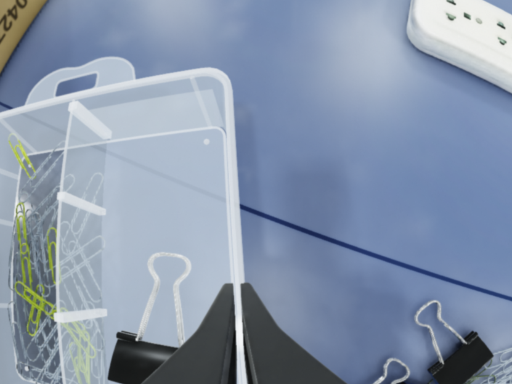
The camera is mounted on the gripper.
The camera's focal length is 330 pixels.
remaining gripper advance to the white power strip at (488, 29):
9.0 centimeters
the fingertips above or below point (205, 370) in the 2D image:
above
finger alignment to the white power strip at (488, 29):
16.5 centimeters to the right, then 10.3 centimeters up
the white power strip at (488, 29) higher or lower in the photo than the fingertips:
higher
